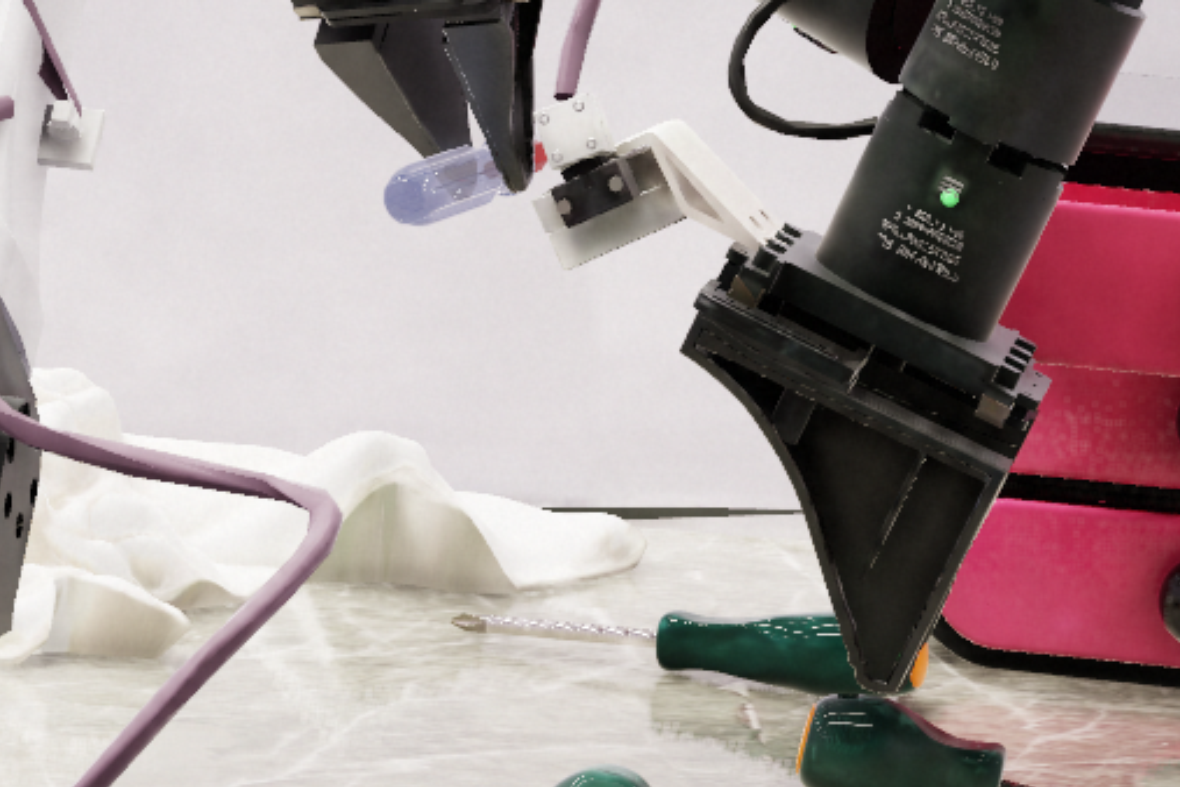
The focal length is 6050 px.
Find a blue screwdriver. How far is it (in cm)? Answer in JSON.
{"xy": [455, 175], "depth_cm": 194.1}
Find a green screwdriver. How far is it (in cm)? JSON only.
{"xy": [843, 753], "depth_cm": 177.9}
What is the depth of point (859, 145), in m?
2.24
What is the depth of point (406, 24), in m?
1.95
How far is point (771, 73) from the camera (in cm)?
224.0
